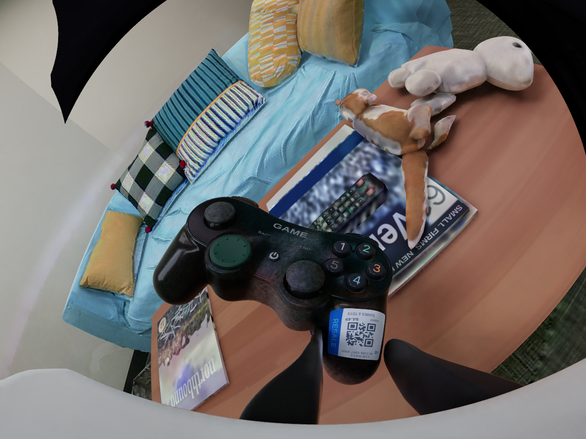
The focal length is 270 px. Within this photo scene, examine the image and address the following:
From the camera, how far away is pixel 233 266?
0.140 meters

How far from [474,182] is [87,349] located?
190.5 centimetres

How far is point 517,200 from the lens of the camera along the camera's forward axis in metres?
0.198

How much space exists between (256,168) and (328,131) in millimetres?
206

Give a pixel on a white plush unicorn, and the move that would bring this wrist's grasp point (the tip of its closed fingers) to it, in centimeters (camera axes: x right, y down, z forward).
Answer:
[497,66], offset (20.4, -25.0, 7.1)

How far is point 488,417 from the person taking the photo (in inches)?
1.36

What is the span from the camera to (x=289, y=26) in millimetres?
923

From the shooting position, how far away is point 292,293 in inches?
5.27

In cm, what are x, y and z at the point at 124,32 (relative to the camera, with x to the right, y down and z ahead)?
(-1.0, -1.1, 1.1)

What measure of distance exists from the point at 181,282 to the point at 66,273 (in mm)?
1673

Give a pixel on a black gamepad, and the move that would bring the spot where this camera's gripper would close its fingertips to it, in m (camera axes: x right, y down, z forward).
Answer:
(295, 271), offset (-0.033, -0.045, -0.011)

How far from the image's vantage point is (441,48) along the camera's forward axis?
0.390m

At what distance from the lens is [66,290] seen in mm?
1166

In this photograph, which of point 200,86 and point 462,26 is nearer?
point 200,86

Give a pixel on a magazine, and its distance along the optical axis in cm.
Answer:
[418, 267], 23.6 cm

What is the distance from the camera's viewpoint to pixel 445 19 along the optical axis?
0.561 metres

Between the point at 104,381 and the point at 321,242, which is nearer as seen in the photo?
the point at 321,242

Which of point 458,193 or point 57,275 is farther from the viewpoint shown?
point 57,275

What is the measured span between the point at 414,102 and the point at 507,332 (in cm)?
30.9

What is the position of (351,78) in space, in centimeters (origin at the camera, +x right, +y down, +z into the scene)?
(15.0, -36.0, 61.3)
